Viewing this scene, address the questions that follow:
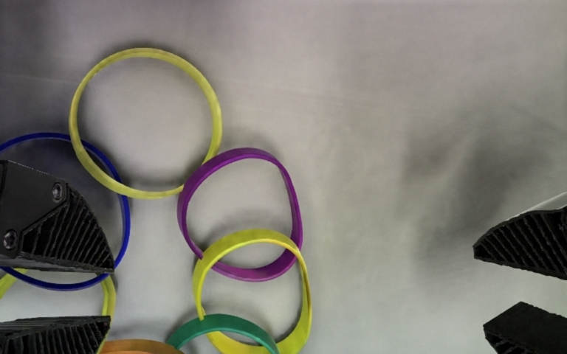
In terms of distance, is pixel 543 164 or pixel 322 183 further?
pixel 543 164

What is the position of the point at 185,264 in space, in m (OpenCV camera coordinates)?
(-0.050, 0.044, 0.245)

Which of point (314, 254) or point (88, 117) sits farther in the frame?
point (314, 254)

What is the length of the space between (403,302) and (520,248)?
116 millimetres

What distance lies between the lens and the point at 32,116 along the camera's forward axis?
0.217 metres

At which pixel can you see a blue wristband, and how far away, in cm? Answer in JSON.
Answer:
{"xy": [15, 273], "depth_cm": 19.2}

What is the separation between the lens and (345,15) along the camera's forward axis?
24.9cm

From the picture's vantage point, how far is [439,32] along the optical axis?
10.39 inches

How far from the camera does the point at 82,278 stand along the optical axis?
23.2cm

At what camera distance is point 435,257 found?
283mm

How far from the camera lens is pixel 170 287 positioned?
0.244 meters

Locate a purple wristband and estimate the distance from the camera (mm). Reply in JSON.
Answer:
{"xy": [225, 159], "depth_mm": 211}

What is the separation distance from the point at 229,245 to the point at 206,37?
0.100 metres

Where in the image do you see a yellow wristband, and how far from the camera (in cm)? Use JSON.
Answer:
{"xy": [210, 259], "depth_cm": 22.4}

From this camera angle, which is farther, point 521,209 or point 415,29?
point 521,209

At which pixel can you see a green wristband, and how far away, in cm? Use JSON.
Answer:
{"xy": [193, 331], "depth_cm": 23.0}

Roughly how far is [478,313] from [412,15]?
18.2 centimetres

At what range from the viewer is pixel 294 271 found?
261mm

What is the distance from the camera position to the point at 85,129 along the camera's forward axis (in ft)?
0.734

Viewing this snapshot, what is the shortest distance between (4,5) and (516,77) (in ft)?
0.874

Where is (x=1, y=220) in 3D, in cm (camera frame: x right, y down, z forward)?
(-7.1, 1.1, 12.1)
